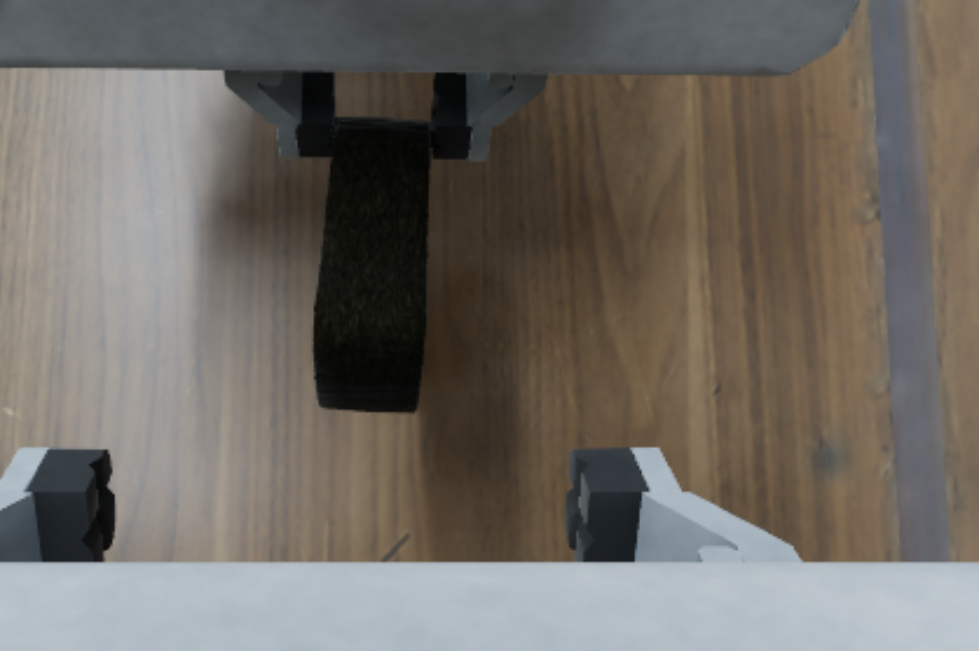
**Question:** In the wrist cam view, is the spot at pixel (418,1) up or down from where the gripper points, and by how much?
**Answer:** 0.072 metres up

**Question:** What's the along-axis gap between the gripper tips and the spot at pixel (122,272)?
**Answer:** 0.233 metres

**Question:** Give me the side offset to the spot at pixel (43,324), measured from the fingertips.
**Answer:** 0.117 metres left

**Question:** How far does the TCP still need to travel forward to reach the level of the spot at pixel (43,324)?
**Answer:** 0.223 metres

**Question:** how much further does the gripper need to advance to be level with the spot at pixel (418,1)
**Answer:** 0.073 metres

**Question:** What's the sideways correction so the jaws line up with the spot at pixel (122,272)?
**Answer:** 0.087 metres left

**Question:** right of the claw: the spot at pixel (418,1)? Return a boolean.
**Answer:** true

